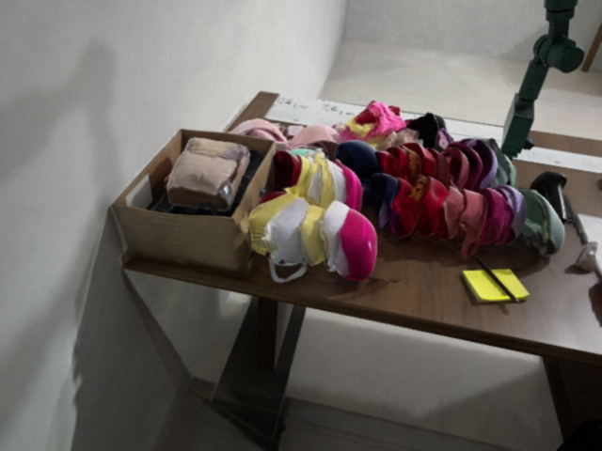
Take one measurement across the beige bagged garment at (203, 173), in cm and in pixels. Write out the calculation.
Physical size ≈ 13.4 cm
Opposite edges: (172, 169), (240, 179)
Apparent size = √((240 - 172)² + (179 - 169)²) = 69 px
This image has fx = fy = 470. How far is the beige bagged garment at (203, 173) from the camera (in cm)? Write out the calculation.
Depth = focal length × physical size / apparent size = 470 × 13.4 / 69 = 91.3 cm
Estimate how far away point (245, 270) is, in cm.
87.6
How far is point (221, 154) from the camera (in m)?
0.946
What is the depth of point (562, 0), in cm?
90.1
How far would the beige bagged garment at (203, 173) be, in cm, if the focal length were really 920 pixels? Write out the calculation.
Depth = focal length × physical size / apparent size = 920 × 13.4 / 69 = 178.7 cm
